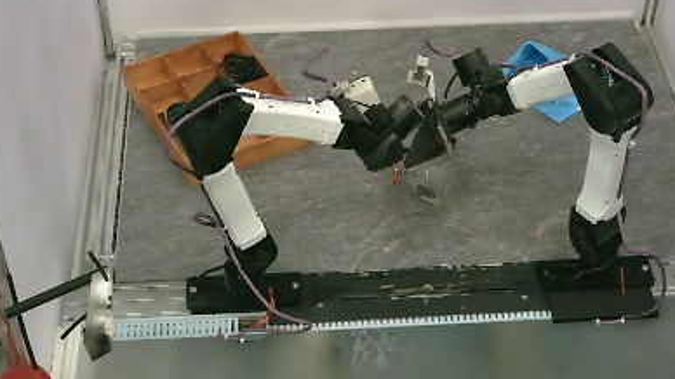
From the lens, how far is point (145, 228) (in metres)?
2.26

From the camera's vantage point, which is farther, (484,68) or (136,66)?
(136,66)

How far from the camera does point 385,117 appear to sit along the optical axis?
1982 mm

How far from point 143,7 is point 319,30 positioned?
0.38m

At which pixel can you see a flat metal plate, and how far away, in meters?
(416, 178), 2.287 meters

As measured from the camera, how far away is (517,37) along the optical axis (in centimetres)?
266.7

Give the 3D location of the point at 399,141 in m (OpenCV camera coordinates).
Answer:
(0.105, -0.082, 2.107)

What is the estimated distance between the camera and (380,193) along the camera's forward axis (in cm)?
232.1

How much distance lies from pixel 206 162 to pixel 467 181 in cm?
67.5

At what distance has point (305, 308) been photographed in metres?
2.12

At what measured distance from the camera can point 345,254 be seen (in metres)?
2.21

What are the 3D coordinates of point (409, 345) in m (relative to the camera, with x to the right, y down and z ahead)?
(0.120, 0.259, 2.059)

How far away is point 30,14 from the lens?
1.96 meters

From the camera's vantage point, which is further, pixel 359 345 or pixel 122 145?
pixel 122 145

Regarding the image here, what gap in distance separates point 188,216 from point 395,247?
0.39m

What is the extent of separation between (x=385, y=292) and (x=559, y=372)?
0.33 metres

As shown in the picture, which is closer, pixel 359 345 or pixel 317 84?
pixel 359 345

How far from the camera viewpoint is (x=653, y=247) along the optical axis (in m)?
2.22

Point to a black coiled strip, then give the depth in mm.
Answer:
(240, 63), 2518 mm
